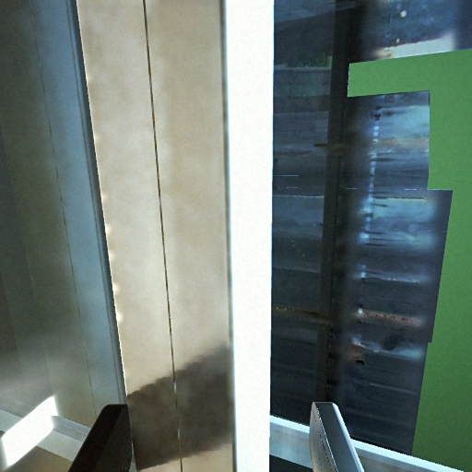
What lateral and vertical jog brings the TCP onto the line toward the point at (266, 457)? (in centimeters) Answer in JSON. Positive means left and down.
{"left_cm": -1.5, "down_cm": 2.1}

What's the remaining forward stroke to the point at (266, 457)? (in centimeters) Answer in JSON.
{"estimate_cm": 0.6}

